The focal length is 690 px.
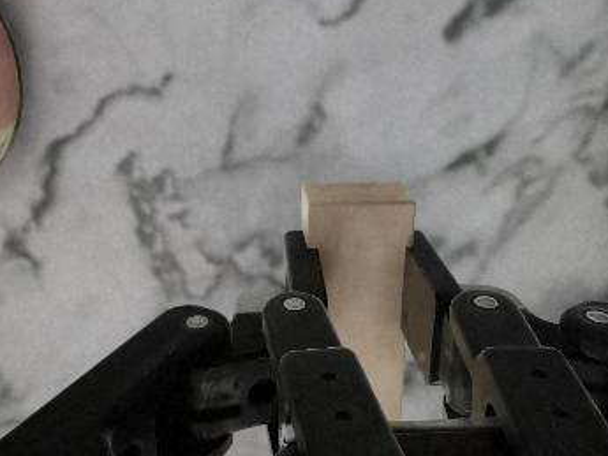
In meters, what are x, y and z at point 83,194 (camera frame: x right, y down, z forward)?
(-0.068, -0.011, 0.206)

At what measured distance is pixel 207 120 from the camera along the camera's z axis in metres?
0.20

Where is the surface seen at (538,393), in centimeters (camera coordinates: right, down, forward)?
(3.2, 2.3, 10.1)

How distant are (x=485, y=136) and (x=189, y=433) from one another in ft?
0.44

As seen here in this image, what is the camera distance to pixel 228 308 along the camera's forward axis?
0.739 feet

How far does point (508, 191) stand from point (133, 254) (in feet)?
0.39

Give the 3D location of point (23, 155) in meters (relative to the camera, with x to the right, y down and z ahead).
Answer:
(-0.085, -0.022, 0.200)

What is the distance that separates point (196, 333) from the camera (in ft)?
0.40

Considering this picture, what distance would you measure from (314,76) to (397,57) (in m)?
0.03

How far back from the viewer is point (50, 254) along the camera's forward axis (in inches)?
8.34

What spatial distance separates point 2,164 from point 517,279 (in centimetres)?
16.7

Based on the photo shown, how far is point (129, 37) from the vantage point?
0.19 meters

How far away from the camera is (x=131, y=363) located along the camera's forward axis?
0.11 meters

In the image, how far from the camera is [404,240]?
0.534 feet

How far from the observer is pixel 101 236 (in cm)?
21.2

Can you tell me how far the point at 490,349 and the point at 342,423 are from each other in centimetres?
3.1

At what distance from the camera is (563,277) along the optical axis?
0.23 m

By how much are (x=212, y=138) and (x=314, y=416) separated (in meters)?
0.13
